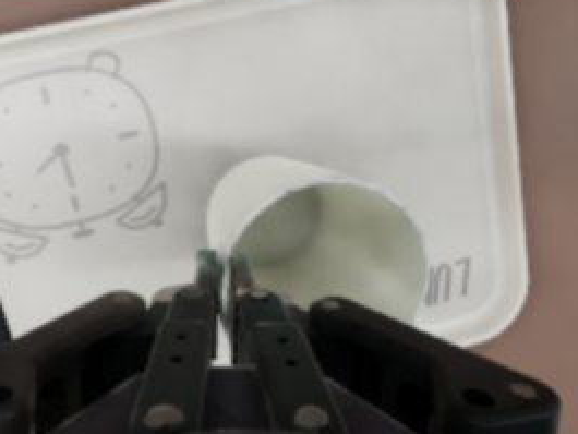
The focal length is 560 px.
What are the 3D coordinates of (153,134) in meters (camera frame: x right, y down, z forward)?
(-0.070, -0.043, 0.267)

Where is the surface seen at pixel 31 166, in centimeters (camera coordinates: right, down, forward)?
(-12.7, -2.5, 25.3)

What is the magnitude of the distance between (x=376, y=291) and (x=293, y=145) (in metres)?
0.096

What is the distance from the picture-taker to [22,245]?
0.863 ft

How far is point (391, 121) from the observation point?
305 millimetres

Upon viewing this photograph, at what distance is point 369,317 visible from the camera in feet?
0.481

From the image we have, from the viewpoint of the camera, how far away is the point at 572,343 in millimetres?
393

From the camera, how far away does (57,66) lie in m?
0.243

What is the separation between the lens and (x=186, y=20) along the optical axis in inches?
10.05

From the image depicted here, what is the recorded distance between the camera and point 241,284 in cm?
16.7

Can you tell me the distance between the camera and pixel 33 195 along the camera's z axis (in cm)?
25.7

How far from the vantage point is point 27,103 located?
244mm

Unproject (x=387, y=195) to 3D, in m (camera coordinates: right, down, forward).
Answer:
(0.030, -0.009, 0.192)
